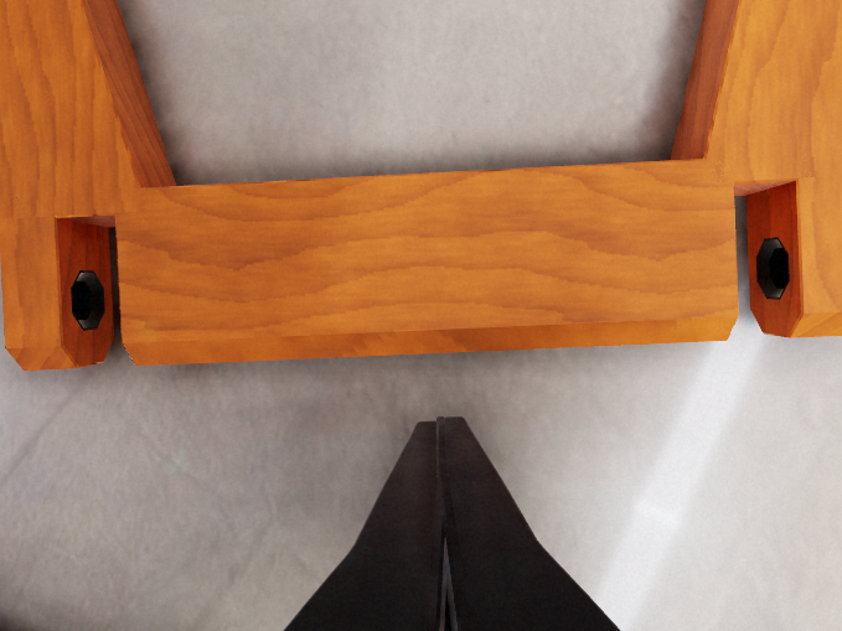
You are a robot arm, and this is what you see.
My fingers need to get to the point at (775, 24). Left or right, up or down, forward or back, by how much each?
In gripper coordinates, the offset from the fingertips to the point at (775, 24) is 49 millimetres right, 57 millimetres up and 31 millimetres forward.

